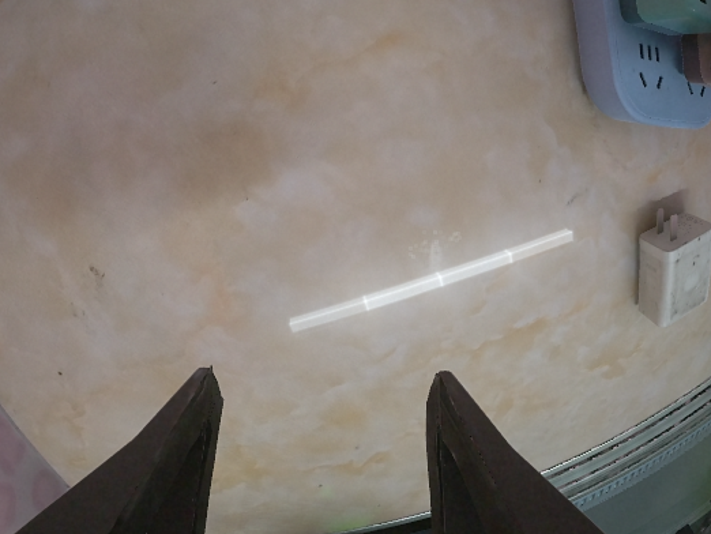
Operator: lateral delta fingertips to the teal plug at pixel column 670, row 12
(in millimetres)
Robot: right 136 millimetres
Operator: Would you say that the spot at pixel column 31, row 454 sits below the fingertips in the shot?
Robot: yes
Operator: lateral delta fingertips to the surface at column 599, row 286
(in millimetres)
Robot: right 174 millimetres
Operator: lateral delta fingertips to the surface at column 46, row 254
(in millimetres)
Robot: left 160 millimetres
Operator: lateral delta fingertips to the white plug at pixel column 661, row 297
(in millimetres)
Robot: right 209 millimetres
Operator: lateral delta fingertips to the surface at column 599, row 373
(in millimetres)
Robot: right 206 millimetres
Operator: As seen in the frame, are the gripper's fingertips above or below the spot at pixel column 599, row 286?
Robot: below
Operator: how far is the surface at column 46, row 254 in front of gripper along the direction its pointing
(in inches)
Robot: 3.5 inches
